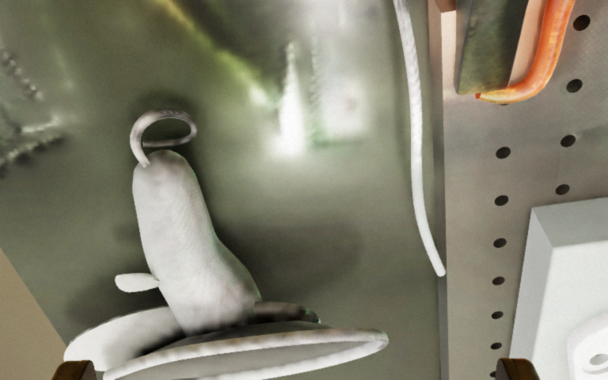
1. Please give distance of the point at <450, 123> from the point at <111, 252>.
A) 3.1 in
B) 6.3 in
B
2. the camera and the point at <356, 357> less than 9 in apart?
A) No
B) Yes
A
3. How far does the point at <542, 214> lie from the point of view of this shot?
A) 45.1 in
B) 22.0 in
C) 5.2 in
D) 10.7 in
D
